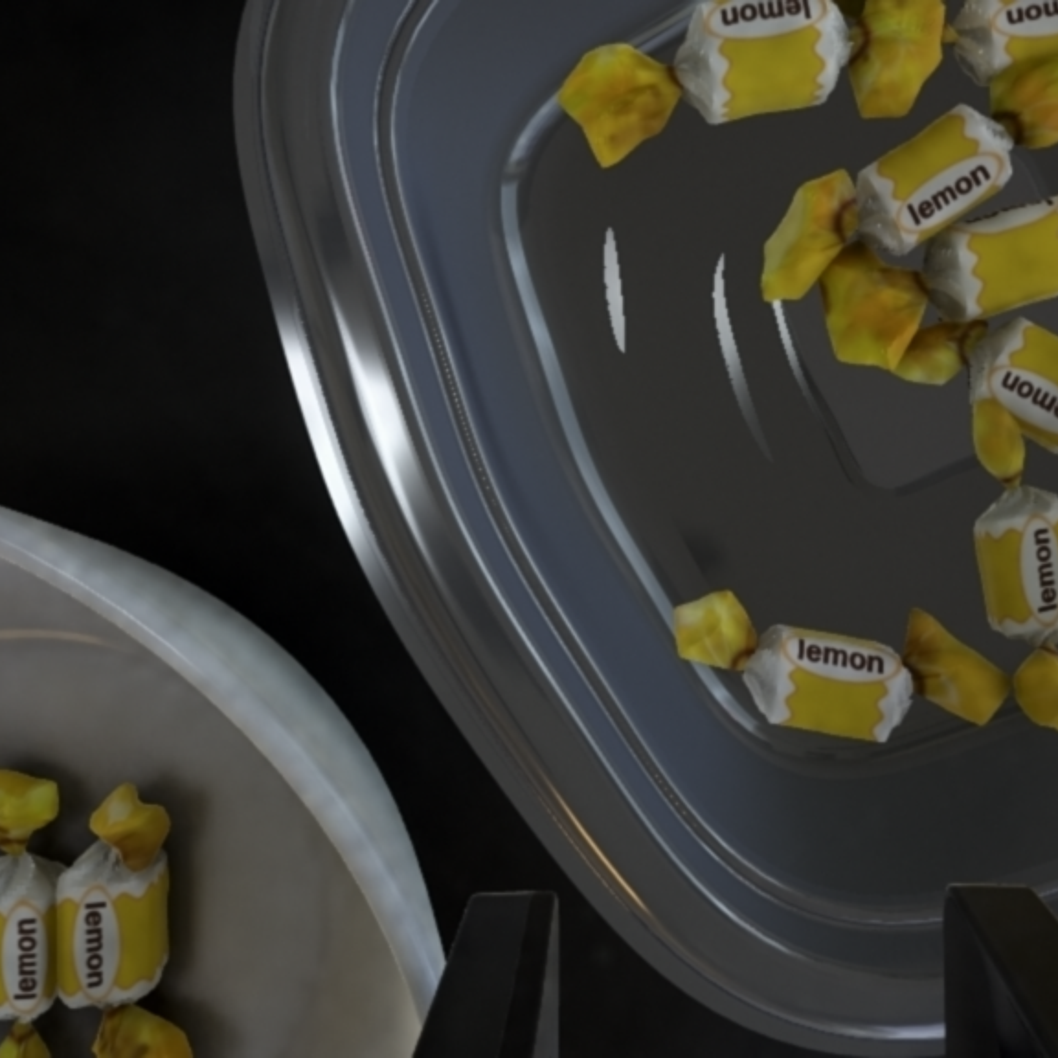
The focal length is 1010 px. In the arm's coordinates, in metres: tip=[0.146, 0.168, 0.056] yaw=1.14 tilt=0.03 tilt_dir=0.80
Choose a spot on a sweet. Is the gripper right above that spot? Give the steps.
Sweet: at (1011, 540)
Going straight down, the gripper lands at: (706, 801)
Error right in the picture ≈ 0.051 m
Error up in the picture ≈ 0.032 m
Picture right, in the arm's axes = (cos(yaw), sin(yaw)) = (cos(1.14), sin(1.14)) = (0.418, 0.909)
Picture up, in the arm's axes = (-sin(yaw), cos(yaw)) = (-0.909, 0.418)
Move = error right × picture right + error up × picture up = 0.051 × (0.418, 0.909) + 0.032 × (-0.909, 0.418) = (-0.008, 0.060) m
New position = tip + move = (0.146, 0.168) + (-0.008, 0.060) = (0.138, 0.228) m
Distance to move = √((-0.008)² + 0.060²) = 0.061 m
Lined up (within 0.02 m)? 0.061 ≥ 0.02, so no
